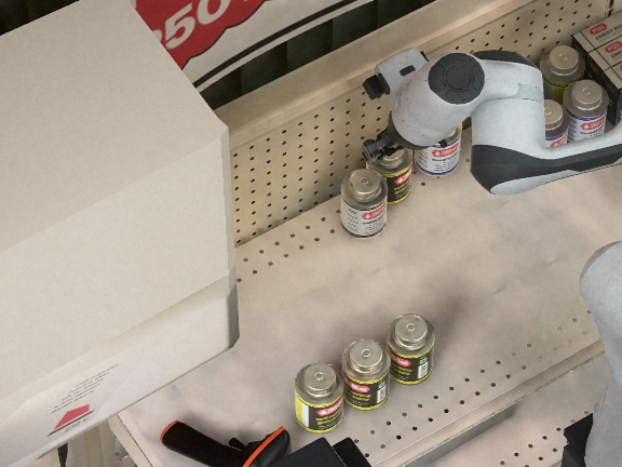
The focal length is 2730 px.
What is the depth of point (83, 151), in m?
2.933
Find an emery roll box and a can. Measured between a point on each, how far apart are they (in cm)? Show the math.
Emery roll box: pixel (614, 53), depth ≈ 392.9 cm
Can: pixel (361, 221), depth ≈ 380.6 cm
Difference across the image ≈ 43.6 cm
Depth difference = 392.9 − 380.6 = 12.3 cm
Distance = √(difference across the image² + depth difference²) = √(43.6² + 12.3²) = 45.3 cm
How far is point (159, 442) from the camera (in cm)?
365.1
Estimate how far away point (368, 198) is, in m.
3.780
